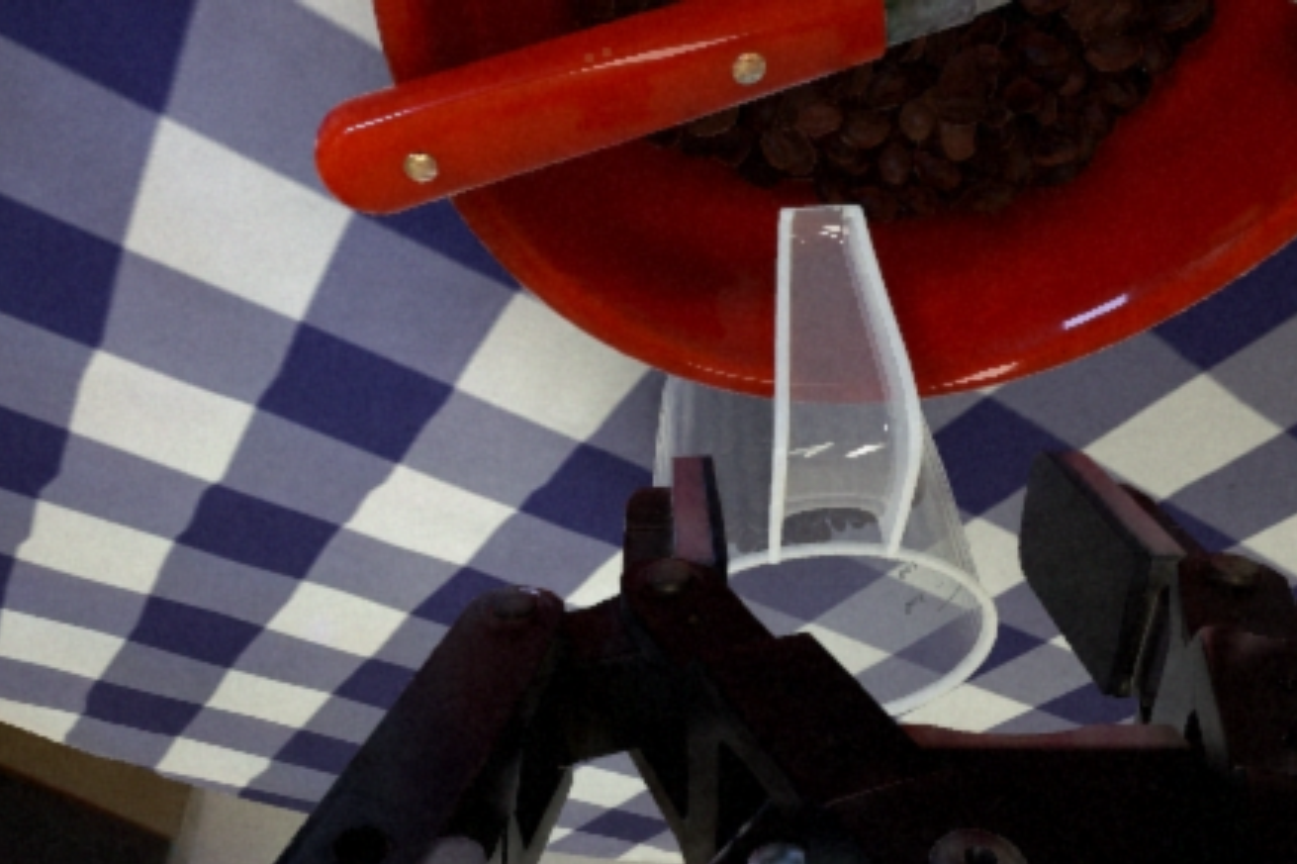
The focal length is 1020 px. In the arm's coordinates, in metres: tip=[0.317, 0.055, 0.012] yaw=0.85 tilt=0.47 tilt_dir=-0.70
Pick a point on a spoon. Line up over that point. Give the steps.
Spoon: pixel (529, 123)
Going straight down, the gripper lands at: (818, 239)
Gap right in the image ≈ -0.052 m
Gap up in the image ≈ 0.049 m
Image right, in the arm's axes = (cos(yaw), sin(yaw)) = (cos(0.85), sin(0.85)) = (0.660, 0.751)
Image up, in the arm's axes = (-sin(yaw), cos(yaw)) = (-0.751, 0.660)
Move = gap right × image right + gap up × image up = -0.052 × (0.660, 0.751) + 0.049 × (-0.751, 0.660) = (-0.071, -0.007) m
New position = tip + move = (0.317, 0.055) + (-0.071, -0.007) = (0.246, 0.048) m
Length of the move = √((-0.071)² + (-0.007)²) = 0.071 m
Lined up to begin with (within 0.02 m)? 0.071 ≥ 0.02, so no
